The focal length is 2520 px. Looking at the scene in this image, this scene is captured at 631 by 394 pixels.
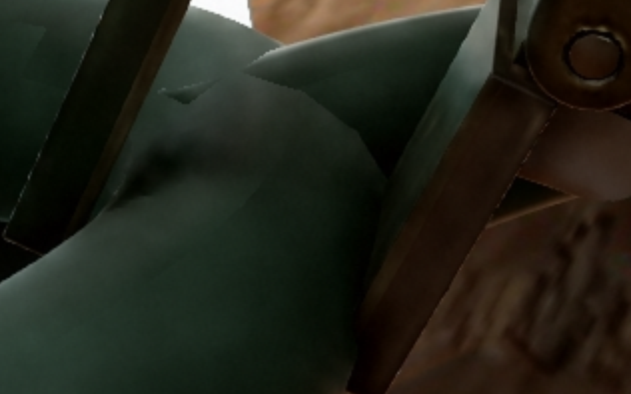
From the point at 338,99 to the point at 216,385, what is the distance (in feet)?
0.156

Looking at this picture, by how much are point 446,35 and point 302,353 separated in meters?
0.051

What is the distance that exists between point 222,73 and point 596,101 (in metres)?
0.053

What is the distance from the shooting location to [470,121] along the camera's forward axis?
22.2 centimetres

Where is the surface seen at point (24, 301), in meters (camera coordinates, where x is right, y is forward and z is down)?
(-0.025, 0.214, 0.009)

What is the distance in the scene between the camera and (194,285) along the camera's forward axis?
0.719ft

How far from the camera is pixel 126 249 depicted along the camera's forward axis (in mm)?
221

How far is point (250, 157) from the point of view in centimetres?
23.8

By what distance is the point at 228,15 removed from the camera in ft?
1.219

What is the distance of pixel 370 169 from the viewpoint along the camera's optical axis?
0.250 m

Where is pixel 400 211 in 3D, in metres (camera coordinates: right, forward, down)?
(0.008, 0.234, 0.001)

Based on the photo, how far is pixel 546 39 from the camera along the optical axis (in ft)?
0.703

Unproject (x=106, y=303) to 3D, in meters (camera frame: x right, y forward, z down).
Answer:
(-0.018, 0.214, 0.009)

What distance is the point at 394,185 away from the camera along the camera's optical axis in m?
0.245

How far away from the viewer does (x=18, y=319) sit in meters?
0.211
